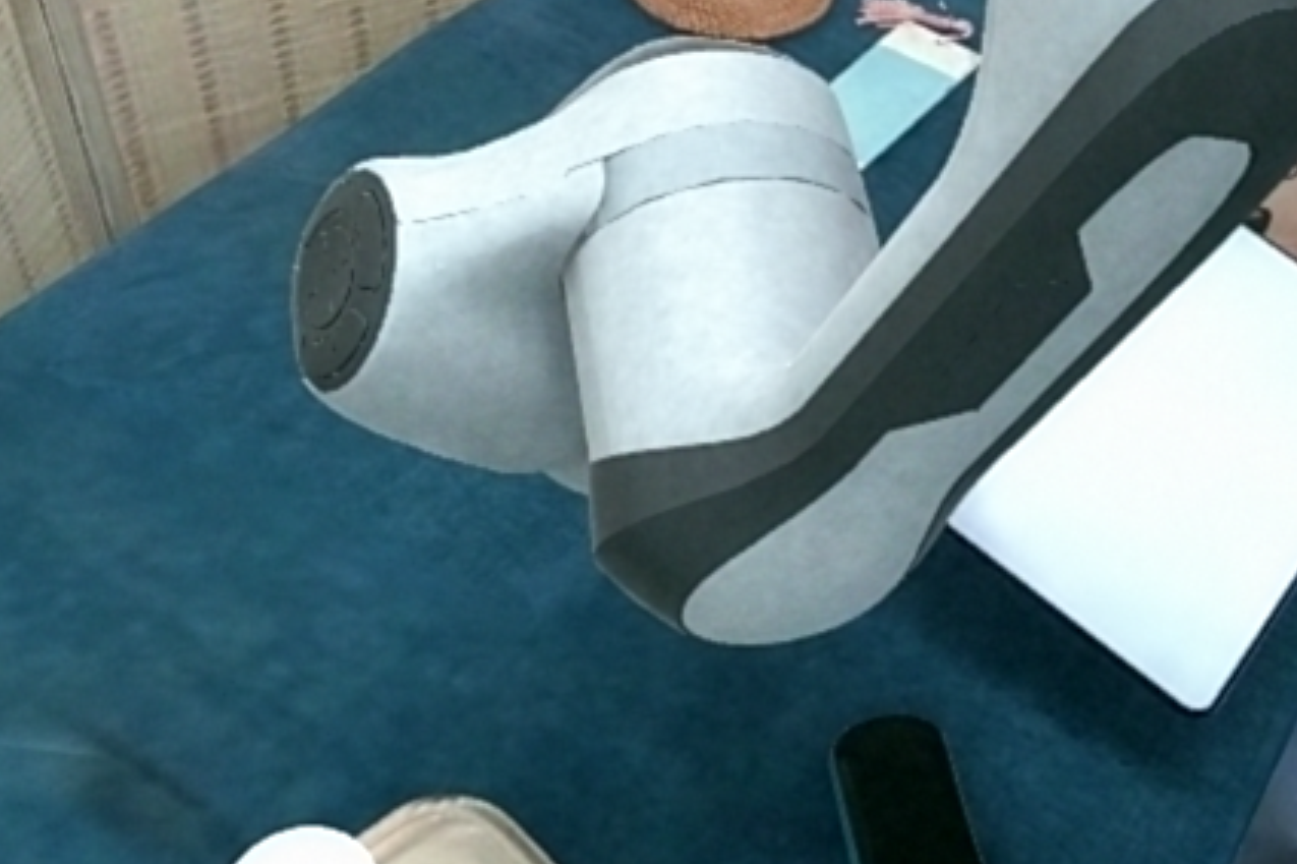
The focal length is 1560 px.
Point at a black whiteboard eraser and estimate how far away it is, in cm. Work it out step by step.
Position in the image: (898, 758)
Edges: (851, 860), (973, 832)
Size in pixels = √((973 - 851)² + (860 - 832)²) = 125 px
True size ≈ 5.3 cm
Distance from the camera = focal length · true size / size in pixels = 1560 · 5.3 / 125 = 66.1 cm
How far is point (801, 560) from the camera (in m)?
0.402
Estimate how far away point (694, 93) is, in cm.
44.3
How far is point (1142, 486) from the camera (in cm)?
74.8
